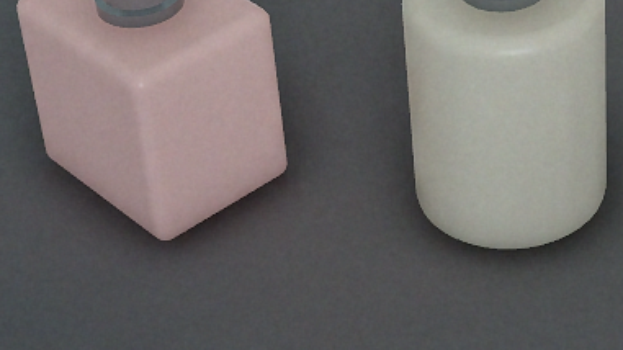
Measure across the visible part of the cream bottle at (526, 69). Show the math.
Actual size ≈ 2.8 cm
Endpoints: (407, 71), (604, 69)
Size in pixels = √((604 - 407)² + (71 - 69)²) = 197 px
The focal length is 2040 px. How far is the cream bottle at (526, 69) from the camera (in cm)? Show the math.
Distance = focal length · actual size / size in pixels = 2040 · 2.8 / 197 = 29.0 cm
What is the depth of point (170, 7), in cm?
29.9
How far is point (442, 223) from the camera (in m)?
0.30
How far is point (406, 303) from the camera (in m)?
0.29
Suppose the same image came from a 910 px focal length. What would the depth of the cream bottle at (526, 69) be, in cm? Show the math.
Distance = focal length · actual size / size in pixels = 910 · 2.8 / 197 = 12.9 cm
